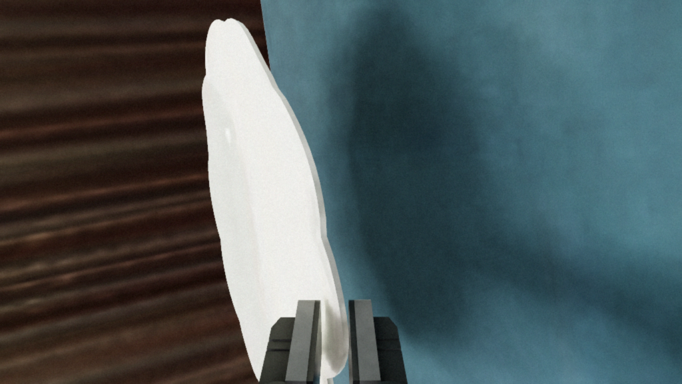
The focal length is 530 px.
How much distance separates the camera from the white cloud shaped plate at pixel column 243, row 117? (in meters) 0.223
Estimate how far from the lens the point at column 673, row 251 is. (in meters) 0.142
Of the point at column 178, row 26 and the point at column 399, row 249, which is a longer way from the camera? point at column 178, row 26
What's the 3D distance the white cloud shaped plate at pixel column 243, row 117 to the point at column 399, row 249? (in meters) 0.105
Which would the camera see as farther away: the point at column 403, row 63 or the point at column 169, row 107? point at column 169, row 107
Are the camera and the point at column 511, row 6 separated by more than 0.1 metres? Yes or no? Yes.
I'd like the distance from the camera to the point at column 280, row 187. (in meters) 0.195
